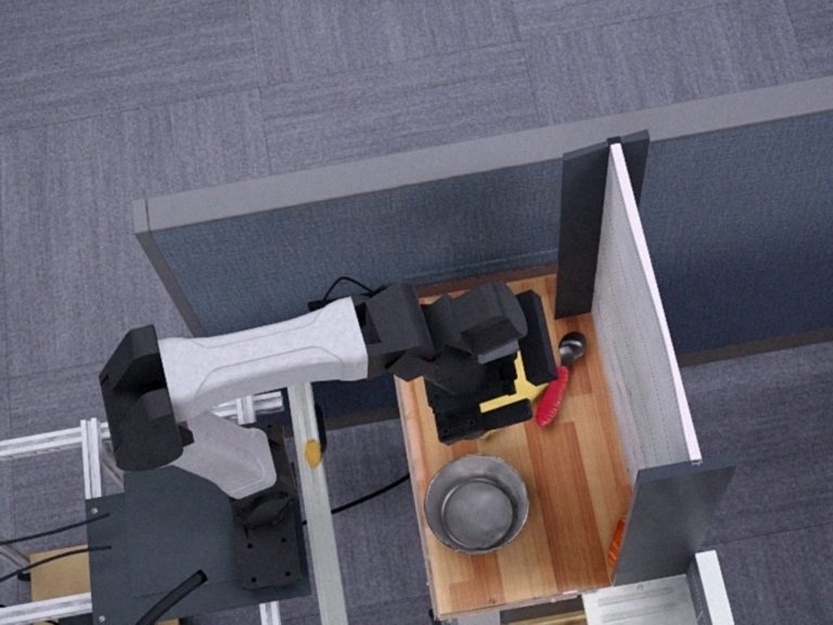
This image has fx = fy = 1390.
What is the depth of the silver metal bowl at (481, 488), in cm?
160.6
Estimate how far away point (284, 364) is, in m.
1.238
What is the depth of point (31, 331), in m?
2.439
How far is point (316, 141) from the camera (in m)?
2.553
